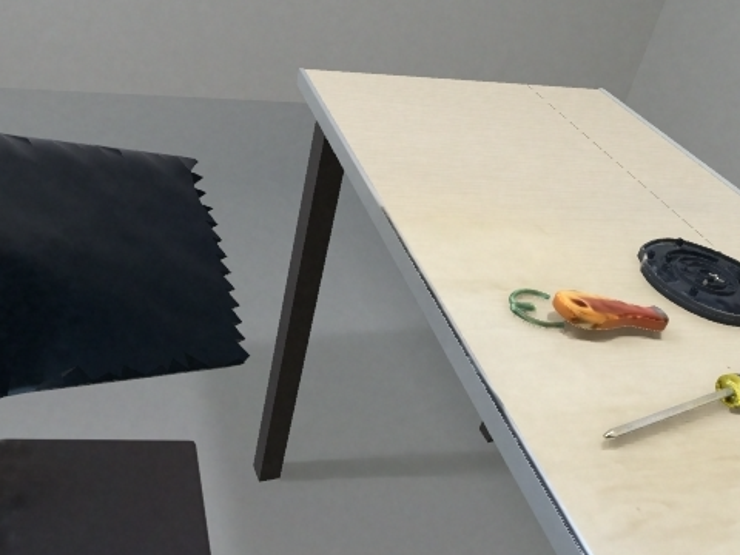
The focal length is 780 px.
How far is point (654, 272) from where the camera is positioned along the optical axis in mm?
802

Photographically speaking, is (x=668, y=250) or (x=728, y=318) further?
(x=668, y=250)

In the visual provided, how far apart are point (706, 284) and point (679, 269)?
0.103 feet

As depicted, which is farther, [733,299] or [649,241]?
[649,241]

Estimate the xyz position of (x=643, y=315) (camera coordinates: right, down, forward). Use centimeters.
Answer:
(25.0, 3.4, 70.8)

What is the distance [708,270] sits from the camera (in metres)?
0.83

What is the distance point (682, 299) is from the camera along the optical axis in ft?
2.54

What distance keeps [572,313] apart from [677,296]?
161 mm

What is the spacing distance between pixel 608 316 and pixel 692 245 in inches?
10.21

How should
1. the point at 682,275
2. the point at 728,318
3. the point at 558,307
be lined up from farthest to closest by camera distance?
the point at 682,275 > the point at 728,318 > the point at 558,307

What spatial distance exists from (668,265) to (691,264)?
4.2cm

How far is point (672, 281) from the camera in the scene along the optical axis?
0.80 m

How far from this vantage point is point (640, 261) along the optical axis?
84.0 centimetres

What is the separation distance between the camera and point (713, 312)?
763 mm

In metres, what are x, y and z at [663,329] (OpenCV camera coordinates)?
(0.272, 0.048, 0.716)

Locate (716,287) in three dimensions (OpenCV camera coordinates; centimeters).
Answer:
(36.1, 1.0, 80.6)

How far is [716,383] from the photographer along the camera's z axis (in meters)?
0.66

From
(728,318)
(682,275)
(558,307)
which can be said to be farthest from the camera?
(682,275)

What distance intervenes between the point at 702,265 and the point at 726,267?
3.6cm

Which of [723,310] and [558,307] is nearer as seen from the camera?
[558,307]

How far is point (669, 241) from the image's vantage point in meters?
0.88

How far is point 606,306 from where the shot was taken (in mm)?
702
